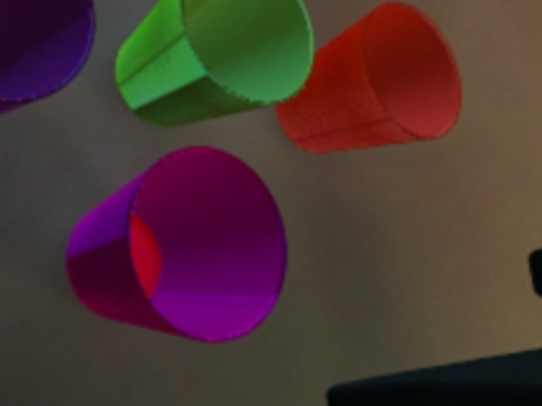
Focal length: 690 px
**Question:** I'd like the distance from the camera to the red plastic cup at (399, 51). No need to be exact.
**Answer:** 0.41 m

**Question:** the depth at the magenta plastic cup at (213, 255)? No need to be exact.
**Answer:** 0.32 m

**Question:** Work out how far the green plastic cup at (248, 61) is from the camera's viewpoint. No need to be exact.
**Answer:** 0.35 m

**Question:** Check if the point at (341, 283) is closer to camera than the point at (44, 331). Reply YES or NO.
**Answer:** NO

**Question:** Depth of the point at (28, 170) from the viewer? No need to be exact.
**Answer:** 0.31 m

